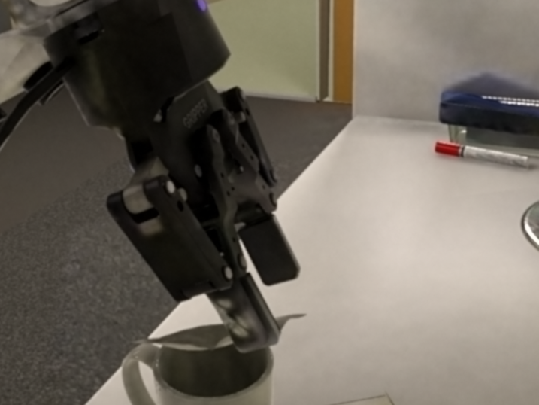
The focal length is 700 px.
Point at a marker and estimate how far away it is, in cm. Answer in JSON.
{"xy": [521, 162], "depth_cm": 92.1}
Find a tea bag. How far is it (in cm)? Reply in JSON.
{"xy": [195, 337], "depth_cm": 35.9}
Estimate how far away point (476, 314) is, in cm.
62.2
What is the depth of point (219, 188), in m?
0.309
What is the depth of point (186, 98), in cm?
32.5
